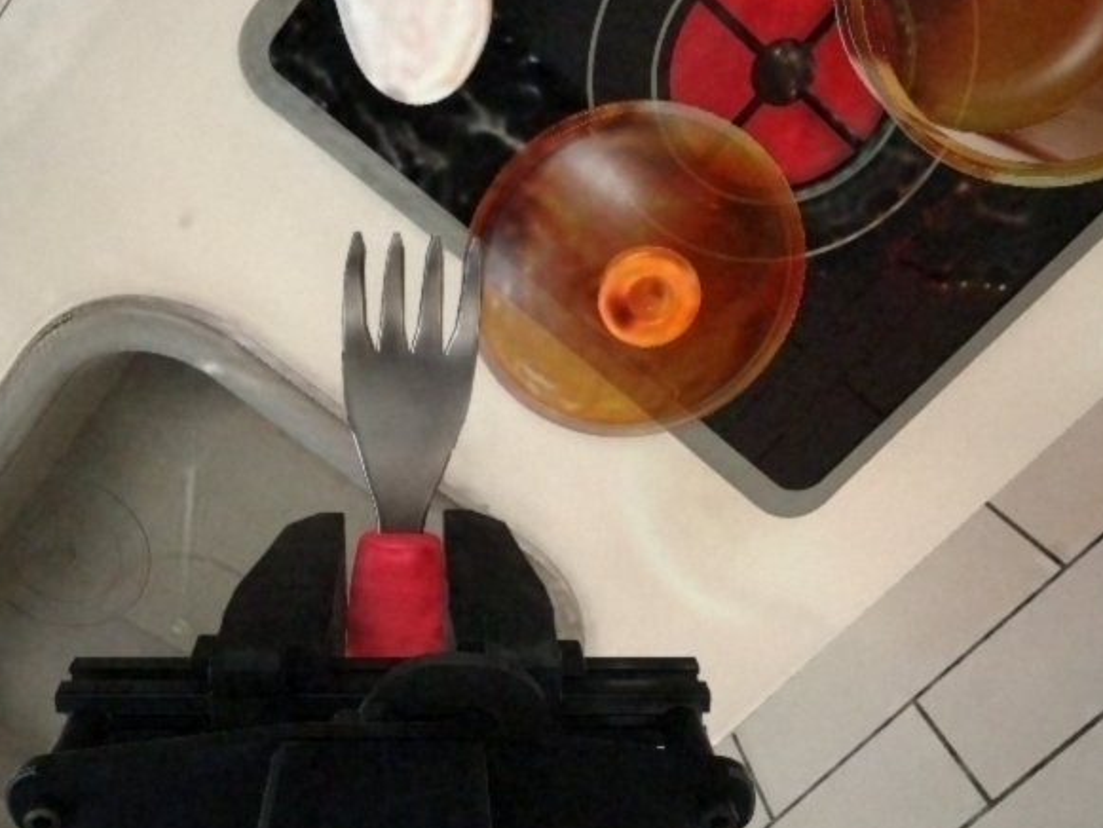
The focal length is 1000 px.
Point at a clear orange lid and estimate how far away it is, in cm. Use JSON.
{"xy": [684, 295], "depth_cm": 23.0}
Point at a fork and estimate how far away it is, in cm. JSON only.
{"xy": [420, 439], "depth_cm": 18.6}
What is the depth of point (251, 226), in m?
0.25
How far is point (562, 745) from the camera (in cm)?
13.6
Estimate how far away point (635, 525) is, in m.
0.28
